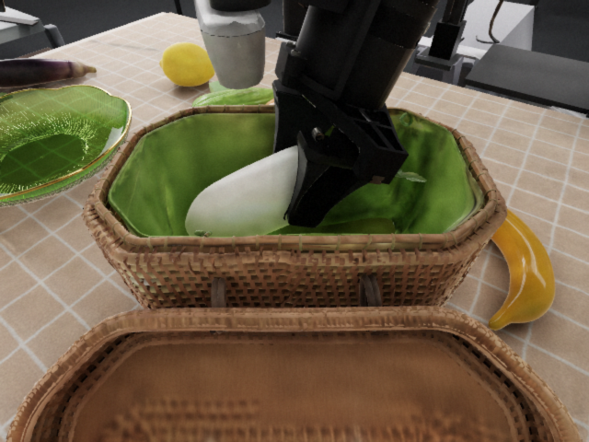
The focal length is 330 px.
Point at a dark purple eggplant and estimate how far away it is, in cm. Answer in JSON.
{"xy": [52, 73], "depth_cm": 56.8}
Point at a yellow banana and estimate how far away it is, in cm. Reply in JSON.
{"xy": [523, 264], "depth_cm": 28.2}
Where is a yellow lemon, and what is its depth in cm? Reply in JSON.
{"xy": [185, 72], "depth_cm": 53.2}
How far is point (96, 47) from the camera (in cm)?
69.3
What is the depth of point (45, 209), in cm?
37.6
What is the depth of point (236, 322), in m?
0.170
